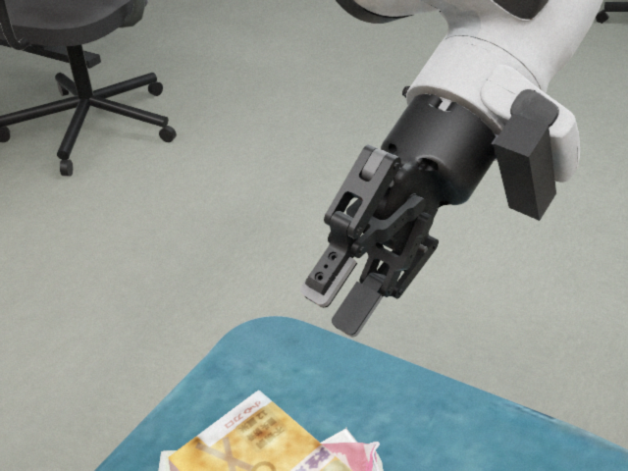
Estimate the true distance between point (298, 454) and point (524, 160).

25.8cm

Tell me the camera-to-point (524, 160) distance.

44.4cm

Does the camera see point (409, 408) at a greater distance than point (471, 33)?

Yes

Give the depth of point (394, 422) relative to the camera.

64.4cm

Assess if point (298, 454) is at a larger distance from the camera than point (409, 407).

No

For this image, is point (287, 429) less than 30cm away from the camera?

No

